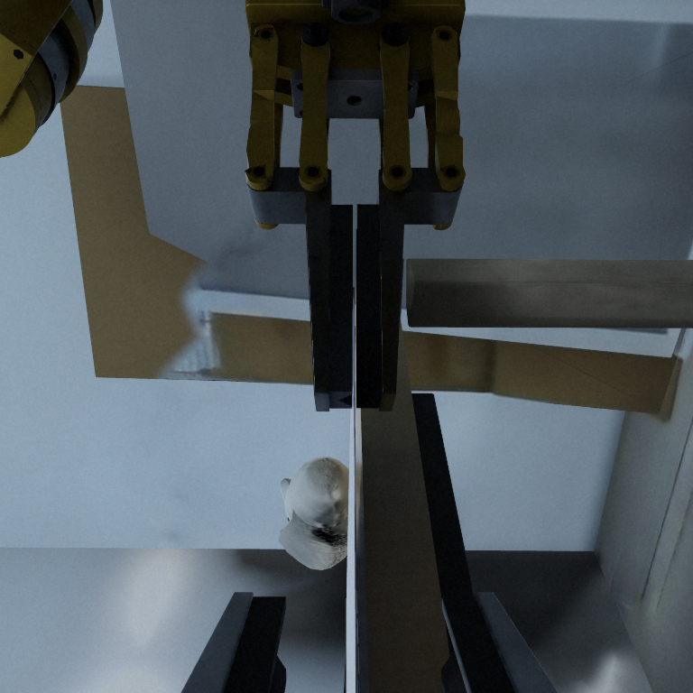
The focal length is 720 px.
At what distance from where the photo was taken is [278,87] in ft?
0.927

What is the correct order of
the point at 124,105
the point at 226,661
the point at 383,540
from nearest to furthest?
the point at 226,661 < the point at 383,540 < the point at 124,105

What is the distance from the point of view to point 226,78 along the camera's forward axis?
4.600ft

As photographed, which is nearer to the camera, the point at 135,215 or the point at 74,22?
the point at 74,22

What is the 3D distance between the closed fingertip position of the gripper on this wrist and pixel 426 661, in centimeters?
6.2

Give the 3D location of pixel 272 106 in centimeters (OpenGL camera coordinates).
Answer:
(-2.6, 8.5, -25.5)

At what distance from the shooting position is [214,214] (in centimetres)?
156.5

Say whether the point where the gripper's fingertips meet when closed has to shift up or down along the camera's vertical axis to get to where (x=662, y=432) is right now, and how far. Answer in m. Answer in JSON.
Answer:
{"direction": "down", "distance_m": 0.133}

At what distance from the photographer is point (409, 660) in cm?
21.8

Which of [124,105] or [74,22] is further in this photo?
[124,105]

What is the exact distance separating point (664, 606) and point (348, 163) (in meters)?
1.223

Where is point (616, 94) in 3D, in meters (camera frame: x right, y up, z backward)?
(0.491, 0.458, -1.312)

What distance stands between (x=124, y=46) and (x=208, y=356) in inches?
28.20

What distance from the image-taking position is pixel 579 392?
169.3 centimetres

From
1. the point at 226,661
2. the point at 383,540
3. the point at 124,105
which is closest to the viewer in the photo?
the point at 226,661

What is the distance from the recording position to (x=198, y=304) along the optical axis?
1690 millimetres

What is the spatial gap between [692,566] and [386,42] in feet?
5.113

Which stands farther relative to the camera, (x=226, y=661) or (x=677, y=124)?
(x=677, y=124)

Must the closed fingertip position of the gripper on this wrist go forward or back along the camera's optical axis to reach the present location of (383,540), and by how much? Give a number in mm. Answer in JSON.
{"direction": "forward", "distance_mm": 97}

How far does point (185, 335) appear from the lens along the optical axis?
173.7 cm

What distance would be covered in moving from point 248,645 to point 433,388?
1623 mm

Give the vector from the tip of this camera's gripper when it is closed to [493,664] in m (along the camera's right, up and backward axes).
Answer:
(0.023, 0.008, 0.031)

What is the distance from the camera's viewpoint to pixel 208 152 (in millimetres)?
1489

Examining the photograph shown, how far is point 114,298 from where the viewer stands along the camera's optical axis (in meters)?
1.712

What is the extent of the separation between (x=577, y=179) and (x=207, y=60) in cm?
75.1

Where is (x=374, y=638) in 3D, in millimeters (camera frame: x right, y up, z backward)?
(9, -91, -225)

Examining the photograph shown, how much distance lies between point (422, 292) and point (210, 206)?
1131 millimetres
